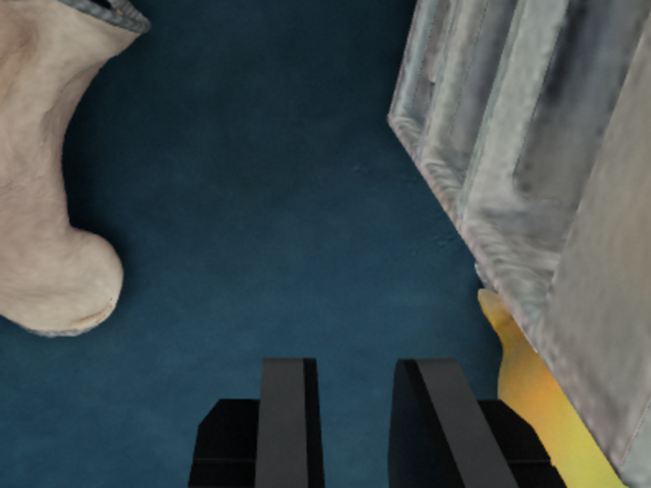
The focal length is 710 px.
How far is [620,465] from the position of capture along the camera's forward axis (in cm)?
14.1

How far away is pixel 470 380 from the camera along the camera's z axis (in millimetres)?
436

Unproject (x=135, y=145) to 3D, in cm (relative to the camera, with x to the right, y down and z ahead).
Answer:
(-9.8, -5.1, 35.6)

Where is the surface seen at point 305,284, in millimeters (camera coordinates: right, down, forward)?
(-12, 22, 399)

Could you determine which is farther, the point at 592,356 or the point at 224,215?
the point at 224,215

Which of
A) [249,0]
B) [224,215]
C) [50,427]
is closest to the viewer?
[249,0]

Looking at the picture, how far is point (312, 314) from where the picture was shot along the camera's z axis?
40.8 cm

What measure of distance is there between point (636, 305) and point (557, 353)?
30 millimetres

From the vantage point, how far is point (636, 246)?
144 mm

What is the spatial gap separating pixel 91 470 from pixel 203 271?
163mm

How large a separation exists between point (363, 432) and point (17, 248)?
0.238 meters

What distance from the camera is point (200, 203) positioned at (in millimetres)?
373

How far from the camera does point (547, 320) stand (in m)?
0.175

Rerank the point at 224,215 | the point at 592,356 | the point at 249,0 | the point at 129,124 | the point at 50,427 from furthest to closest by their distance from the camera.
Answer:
1. the point at 50,427
2. the point at 224,215
3. the point at 129,124
4. the point at 249,0
5. the point at 592,356

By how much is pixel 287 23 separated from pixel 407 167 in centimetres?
9.7

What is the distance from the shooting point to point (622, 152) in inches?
6.01

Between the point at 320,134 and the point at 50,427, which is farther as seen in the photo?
the point at 50,427

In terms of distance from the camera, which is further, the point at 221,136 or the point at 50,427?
the point at 50,427

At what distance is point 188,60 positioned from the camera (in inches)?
13.38

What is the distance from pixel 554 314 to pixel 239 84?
0.728 feet

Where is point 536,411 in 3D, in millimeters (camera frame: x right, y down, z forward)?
(103, 82, 361)

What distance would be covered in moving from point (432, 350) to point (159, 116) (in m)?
0.208

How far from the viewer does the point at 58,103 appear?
29.8cm
